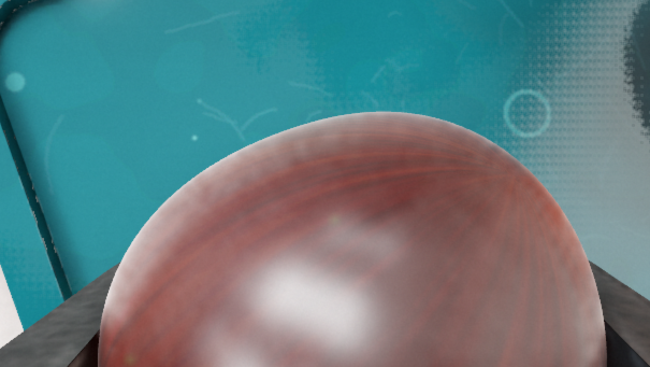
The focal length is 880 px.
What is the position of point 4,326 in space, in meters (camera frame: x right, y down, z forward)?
(-0.078, 0.035, 0.215)

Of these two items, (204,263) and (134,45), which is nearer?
(204,263)

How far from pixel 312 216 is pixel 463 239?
0.052 ft

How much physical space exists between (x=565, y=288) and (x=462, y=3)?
14.4 centimetres

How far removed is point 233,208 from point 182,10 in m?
0.138

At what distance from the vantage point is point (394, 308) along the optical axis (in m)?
0.086

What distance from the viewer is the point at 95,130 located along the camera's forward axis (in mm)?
218

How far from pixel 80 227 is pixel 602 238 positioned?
0.434 feet

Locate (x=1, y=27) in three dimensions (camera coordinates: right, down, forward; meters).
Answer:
(-0.081, -0.039, 0.217)

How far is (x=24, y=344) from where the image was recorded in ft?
0.336

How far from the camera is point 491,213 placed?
9.5 centimetres

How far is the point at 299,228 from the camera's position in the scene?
9.0 cm

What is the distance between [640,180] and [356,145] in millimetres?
152

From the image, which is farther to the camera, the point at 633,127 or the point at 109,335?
the point at 633,127

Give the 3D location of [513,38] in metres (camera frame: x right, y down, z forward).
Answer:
(0.049, -0.038, 0.228)

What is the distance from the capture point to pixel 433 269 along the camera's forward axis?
8.8 centimetres

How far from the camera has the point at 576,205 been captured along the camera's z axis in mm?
227

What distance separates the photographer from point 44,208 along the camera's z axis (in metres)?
0.215

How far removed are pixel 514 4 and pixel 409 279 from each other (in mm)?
158

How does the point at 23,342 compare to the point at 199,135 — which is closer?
the point at 23,342

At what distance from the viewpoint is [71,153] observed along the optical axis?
0.711 feet
